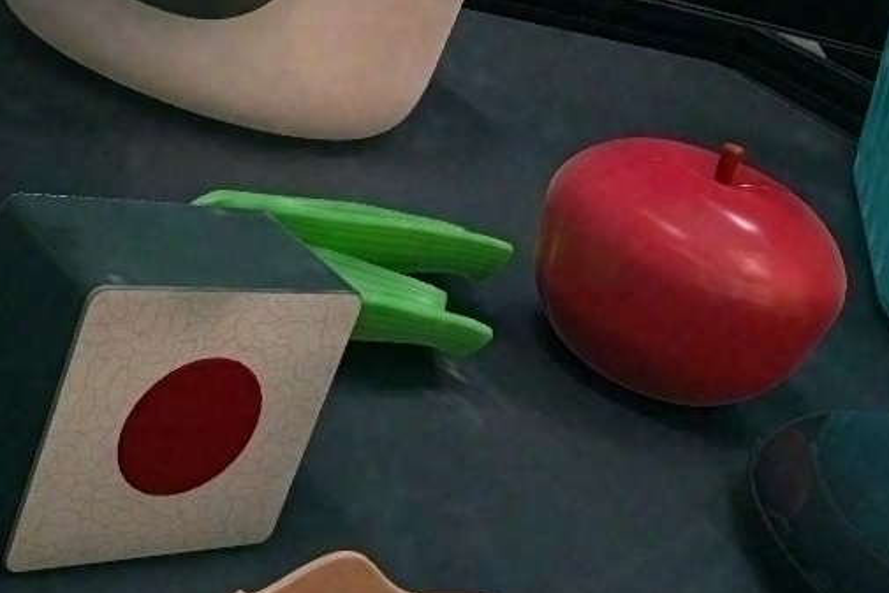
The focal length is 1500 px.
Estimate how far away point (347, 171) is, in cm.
33.4
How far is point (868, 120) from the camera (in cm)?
49.9
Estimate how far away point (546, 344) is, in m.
0.282
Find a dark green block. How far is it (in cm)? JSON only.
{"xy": [141, 322], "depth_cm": 15.5}
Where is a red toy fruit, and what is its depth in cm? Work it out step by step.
Location: (727, 305)
Endpoints: (561, 166), (795, 371)
Span in the image = √((795 − 561)² + (371 − 166)²) = 311 px
True span ≈ 5.4 cm
Depth = focal length × true span / span in the image = 1500 × 5.4 / 311 = 26.0 cm
